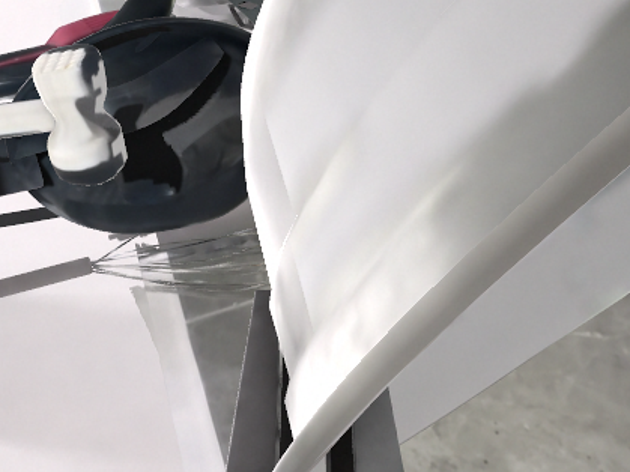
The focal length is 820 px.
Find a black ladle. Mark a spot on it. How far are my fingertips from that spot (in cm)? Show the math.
Where the fingertips would meet: at (312, 344), depth ~ 13.8 cm
Black ladle: at (124, 105), depth ~ 52.1 cm
Forward = object depth - fingertip depth = 52.1 - 13.8 = 38.3 cm
Right of the fingertips ~ -11.7 cm
Down from the fingertips ~ -9.9 cm
Total distance = sqrt(forward**2 + right**2 + down**2) = sqrt(38.3**2 + (-11.7)**2 + (-9.9)**2) = 41.3 cm
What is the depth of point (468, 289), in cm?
7.0
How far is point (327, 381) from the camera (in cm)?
9.5
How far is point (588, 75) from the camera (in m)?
0.071
